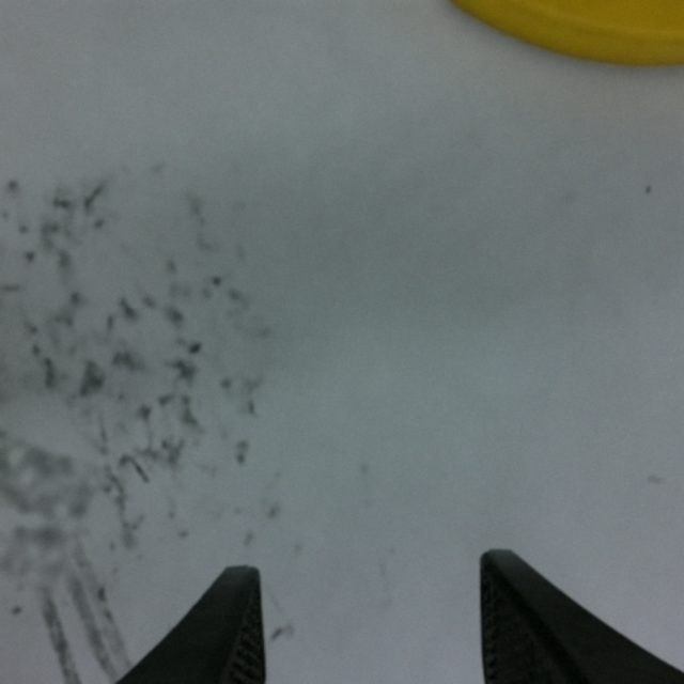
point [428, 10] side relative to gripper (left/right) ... right
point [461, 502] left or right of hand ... right
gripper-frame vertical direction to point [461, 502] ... down
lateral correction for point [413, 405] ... right
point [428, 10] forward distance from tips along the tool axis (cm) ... 14.1
